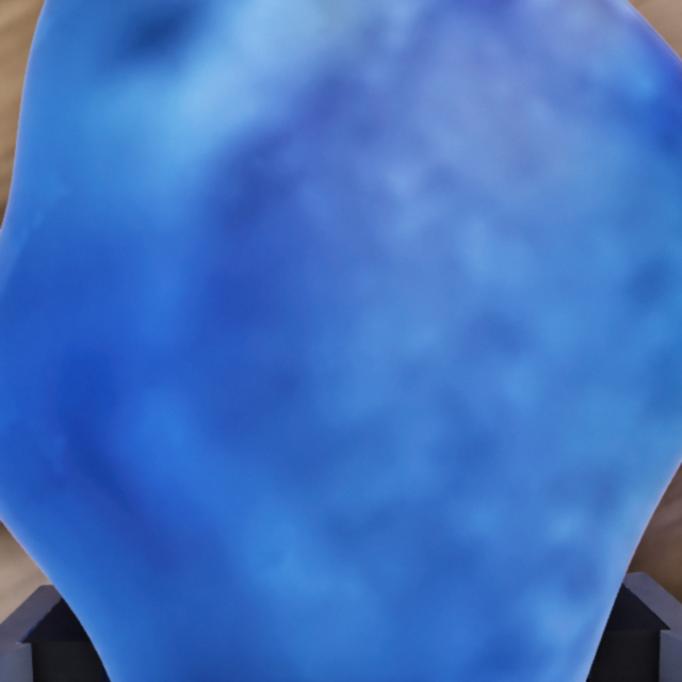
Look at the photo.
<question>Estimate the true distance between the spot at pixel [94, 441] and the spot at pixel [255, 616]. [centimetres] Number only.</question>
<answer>2.3</answer>
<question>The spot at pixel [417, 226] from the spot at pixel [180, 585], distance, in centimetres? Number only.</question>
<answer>4.2</answer>
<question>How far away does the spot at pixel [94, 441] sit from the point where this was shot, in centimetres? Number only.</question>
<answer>5.6</answer>
